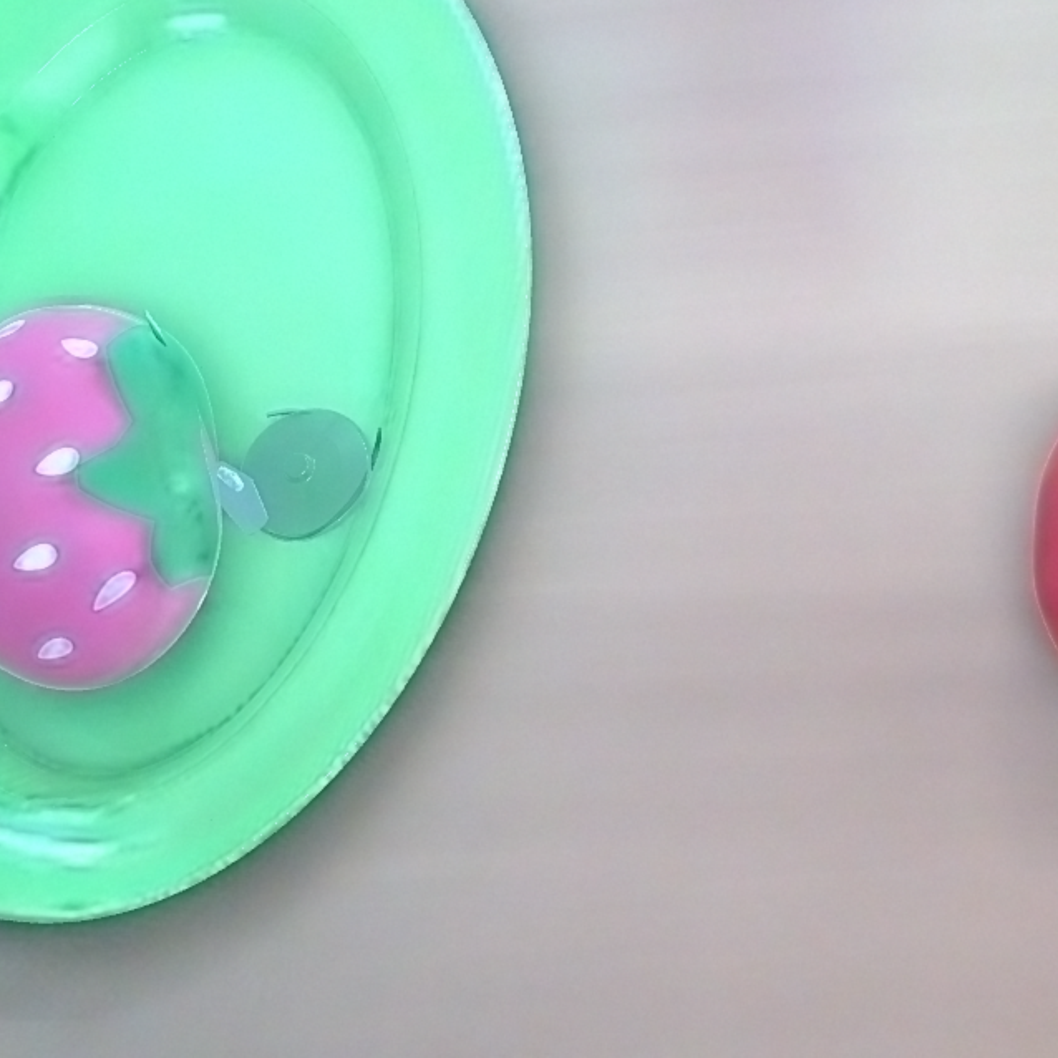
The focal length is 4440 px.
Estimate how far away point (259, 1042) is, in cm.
82.7
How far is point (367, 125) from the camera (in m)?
0.897
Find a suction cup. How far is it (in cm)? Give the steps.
Position in the image: (309, 471)
Endpoints: (283, 539), (326, 409)
Size in the image = sqrt((326 - 283)^2 + (539 - 409)^2) = 137 px
True size: about 2.7 cm
Depth = focal length * true size / size in the image = 4440 * 2.7 / 137 = 87.5 cm
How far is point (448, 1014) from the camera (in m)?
0.821
